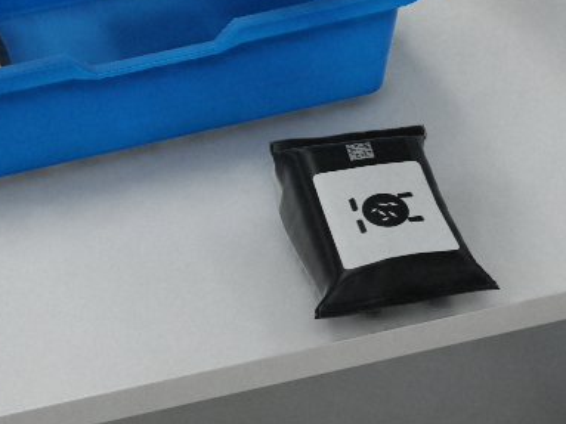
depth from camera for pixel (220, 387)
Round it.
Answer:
32 in, roughly.
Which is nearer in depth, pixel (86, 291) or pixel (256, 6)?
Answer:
That's pixel (86, 291).
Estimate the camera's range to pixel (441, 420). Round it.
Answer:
Pixel (441, 420) sits about 74 in away.
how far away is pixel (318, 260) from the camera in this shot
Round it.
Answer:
It's about 32 in away.
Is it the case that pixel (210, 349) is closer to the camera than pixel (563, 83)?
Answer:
Yes
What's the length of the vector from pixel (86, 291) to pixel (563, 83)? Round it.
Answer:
Around 12 in, point to point.
